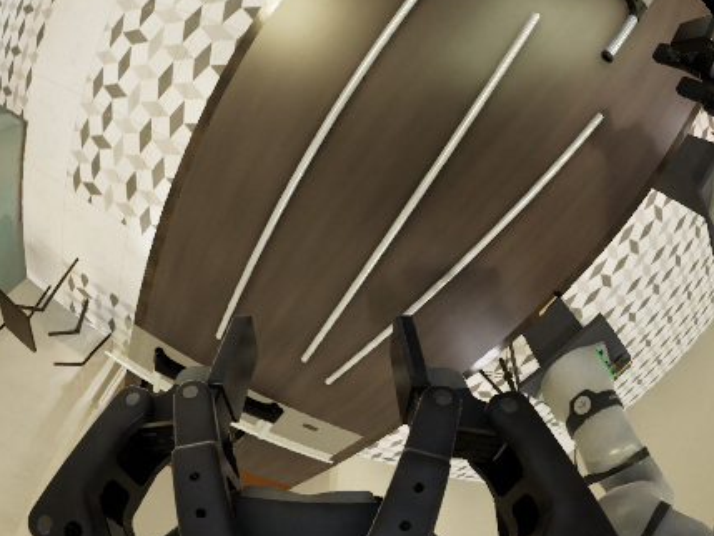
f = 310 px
Q1. Find the distance between the long straight rod at [526, 198] and the camera. Report lengths in cm. Answer in JSON.
A1. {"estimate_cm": 35.7}

Q2. Point [543, 17] and the flat panel at [298, 436]: how much farther off is the second one in cm? Answer in JSON.
A2. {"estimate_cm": 39.4}

Q3. Is point [390, 168] further away from the camera than point [267, 320]? Answer in JSON.
A3. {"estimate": false}

Q4. Which is at less depth: point [297, 183] or point [385, 375]? Answer in JSON.
A4. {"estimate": "point [297, 183]"}

Q5. Between point [152, 445] and point [327, 42], how much farther out is the latter in cm? Answer in JSON.
A5. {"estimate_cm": 21.2}

